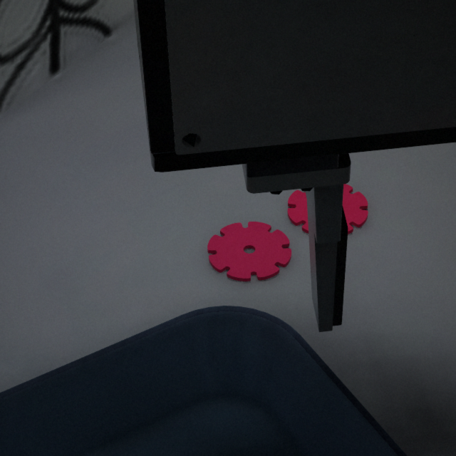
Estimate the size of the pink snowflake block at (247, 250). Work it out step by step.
Physical size ~ 3.0 cm
Edge pixels: (216, 253), (290, 248)
Size in the image = sqrt((290 - 216)**2 + (253 - 248)**2) = 74 px
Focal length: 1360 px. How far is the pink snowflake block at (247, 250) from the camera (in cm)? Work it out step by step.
Distance from the camera = focal length * physical size / size in the image = 1360 * 3.0 / 74 = 55.1 cm
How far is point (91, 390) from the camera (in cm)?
45.3
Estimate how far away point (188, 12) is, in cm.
29.9
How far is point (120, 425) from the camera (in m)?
0.464
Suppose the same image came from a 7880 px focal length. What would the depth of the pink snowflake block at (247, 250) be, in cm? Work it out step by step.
Distance from the camera = focal length * physical size / size in the image = 7880 * 3.0 / 74 = 319.5 cm
